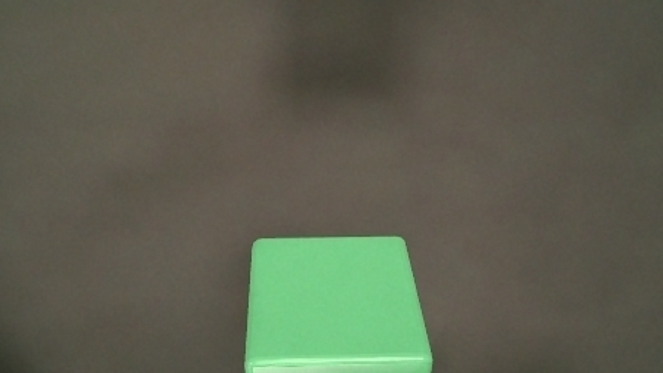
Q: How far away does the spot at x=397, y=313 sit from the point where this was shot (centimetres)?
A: Maybe 12.6 centimetres.
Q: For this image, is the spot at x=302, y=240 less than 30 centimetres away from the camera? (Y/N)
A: Y.
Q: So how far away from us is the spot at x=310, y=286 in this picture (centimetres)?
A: 13.2 centimetres from the camera.
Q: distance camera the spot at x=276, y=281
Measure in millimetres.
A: Roughly 133 millimetres from the viewpoint.
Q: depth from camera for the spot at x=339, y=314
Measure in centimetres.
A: Its depth is about 12.5 centimetres.
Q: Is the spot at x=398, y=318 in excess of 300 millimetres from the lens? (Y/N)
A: N.
